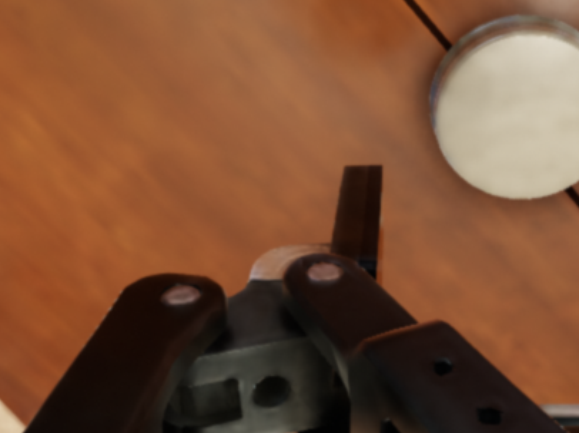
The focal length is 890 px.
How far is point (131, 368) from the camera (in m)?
0.100
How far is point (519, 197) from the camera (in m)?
0.217
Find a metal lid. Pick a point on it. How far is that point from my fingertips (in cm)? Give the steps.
Where the fingertips would meet: pixel (546, 203), depth: about 17.2 cm
Metal lid: pixel (526, 128), depth: about 21.1 cm
Ahead = object depth - fingertip depth = 21.1 - 17.2 = 3.9 cm
Right of the fingertips: about 0.3 cm
Down from the fingertips: about -1.4 cm
Total distance = sqrt(ahead^2 + right^2 + down^2) = sqrt(3.9^2 + 0.3^2 + (-1.4)^2) = 4.2 cm
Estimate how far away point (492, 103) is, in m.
0.208
